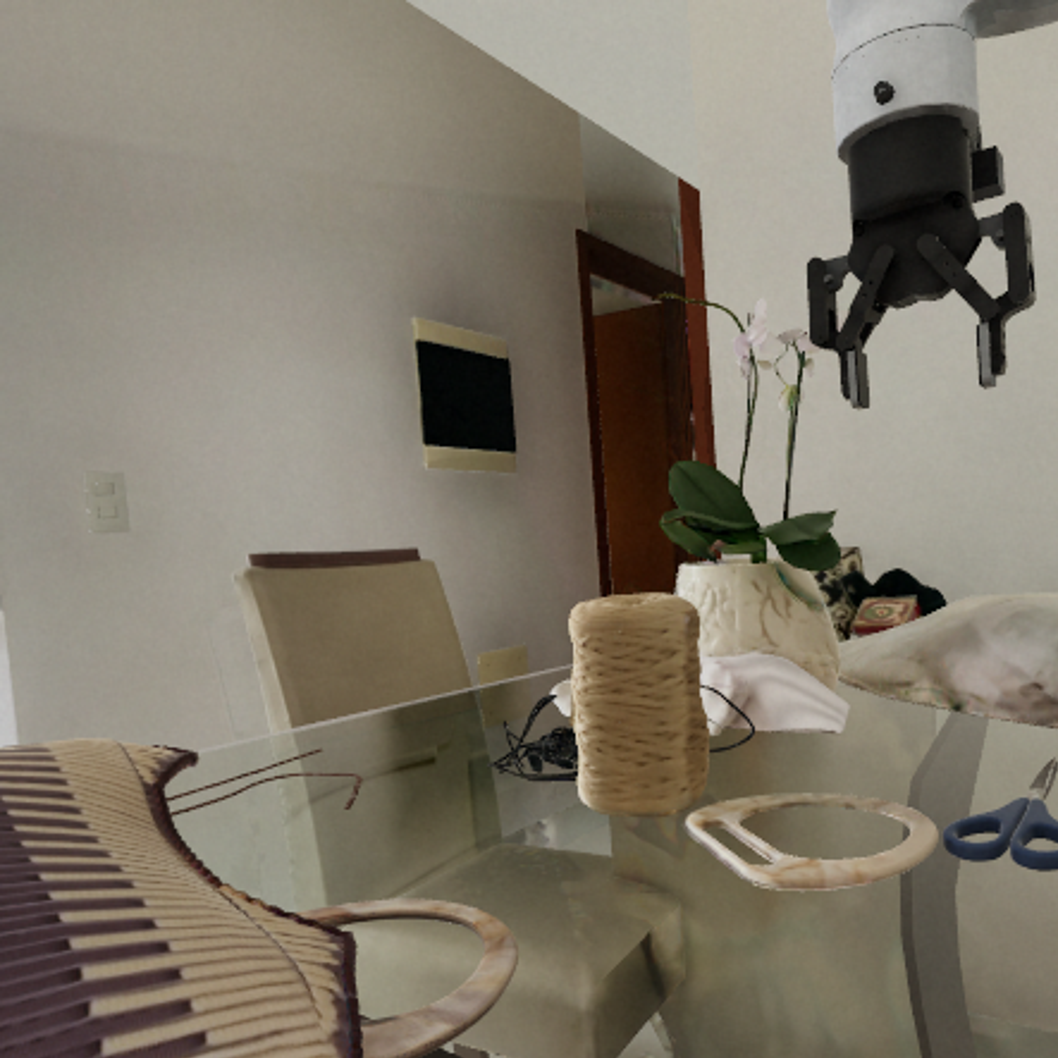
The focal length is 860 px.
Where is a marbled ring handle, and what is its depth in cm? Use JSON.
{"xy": [849, 872], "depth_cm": 44.3}
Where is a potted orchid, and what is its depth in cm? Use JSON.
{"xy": [732, 622], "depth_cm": 88.1}
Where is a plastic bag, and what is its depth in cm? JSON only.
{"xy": [982, 653], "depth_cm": 81.7}
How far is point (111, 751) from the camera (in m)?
0.39
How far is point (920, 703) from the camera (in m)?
0.88
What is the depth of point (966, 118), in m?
0.54
